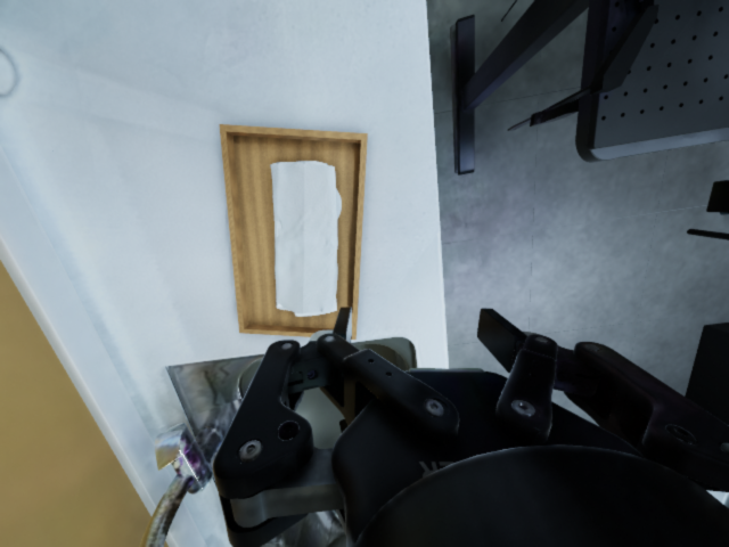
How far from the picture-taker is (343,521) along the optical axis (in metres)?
0.06

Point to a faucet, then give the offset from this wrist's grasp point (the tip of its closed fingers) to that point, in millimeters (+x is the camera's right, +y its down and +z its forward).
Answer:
(193, 468), offset (-339, 321, 257)

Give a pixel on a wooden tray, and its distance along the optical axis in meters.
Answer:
[359, 243], 0.346 meters

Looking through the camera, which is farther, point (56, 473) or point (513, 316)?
point (513, 316)

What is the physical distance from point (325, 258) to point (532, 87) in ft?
4.27

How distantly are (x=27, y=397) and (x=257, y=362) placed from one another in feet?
1.01

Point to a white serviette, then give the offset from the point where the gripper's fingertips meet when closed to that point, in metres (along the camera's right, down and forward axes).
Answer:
(314,192), offset (-0.100, -0.137, 0.152)

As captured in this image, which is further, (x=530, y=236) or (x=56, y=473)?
(x=530, y=236)

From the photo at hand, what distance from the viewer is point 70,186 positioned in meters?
0.35

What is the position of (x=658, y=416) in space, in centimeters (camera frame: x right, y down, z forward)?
(8.7, 4.2, 7.0)

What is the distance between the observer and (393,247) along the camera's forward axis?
37.3 centimetres

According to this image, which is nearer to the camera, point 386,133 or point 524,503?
point 524,503

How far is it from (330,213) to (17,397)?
504 millimetres

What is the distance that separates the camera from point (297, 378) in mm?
106

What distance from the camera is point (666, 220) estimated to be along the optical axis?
1183mm

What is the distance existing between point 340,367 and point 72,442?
0.58 metres

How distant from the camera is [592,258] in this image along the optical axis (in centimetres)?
123.9

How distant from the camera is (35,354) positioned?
1.166 feet

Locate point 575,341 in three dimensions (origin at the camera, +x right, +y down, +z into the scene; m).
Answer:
(1.212, 0.389, 1.374)

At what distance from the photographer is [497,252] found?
1.24 metres
